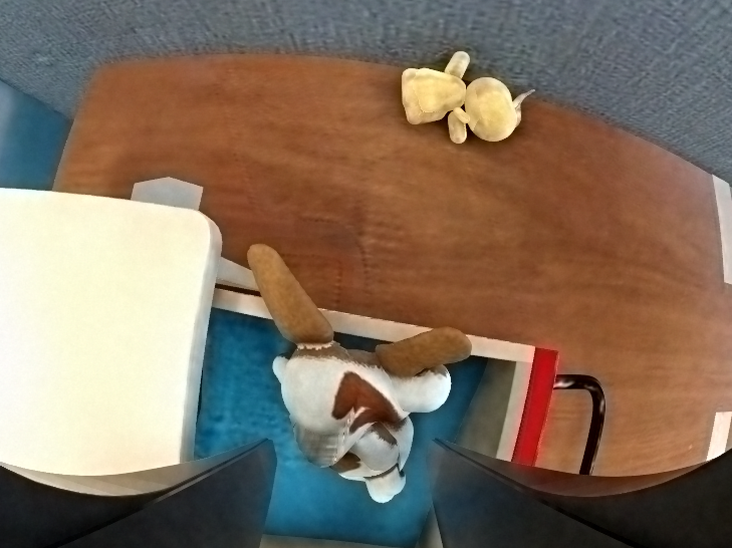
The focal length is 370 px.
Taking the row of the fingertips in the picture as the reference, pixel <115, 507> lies below it.
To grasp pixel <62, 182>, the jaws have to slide left.
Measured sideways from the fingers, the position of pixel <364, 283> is 0.7 cm to the right.
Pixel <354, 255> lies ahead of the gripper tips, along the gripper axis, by 10.8 cm.
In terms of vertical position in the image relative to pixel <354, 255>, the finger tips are further down.
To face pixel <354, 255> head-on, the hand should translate 0.1 cm to the right and 1.9 cm up.
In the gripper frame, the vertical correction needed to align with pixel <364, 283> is 0.6 cm up.
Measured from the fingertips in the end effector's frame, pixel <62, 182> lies 20.0 cm to the left, 6.7 cm up and 13.6 cm forward.
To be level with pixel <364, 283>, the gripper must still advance 10.1 cm.
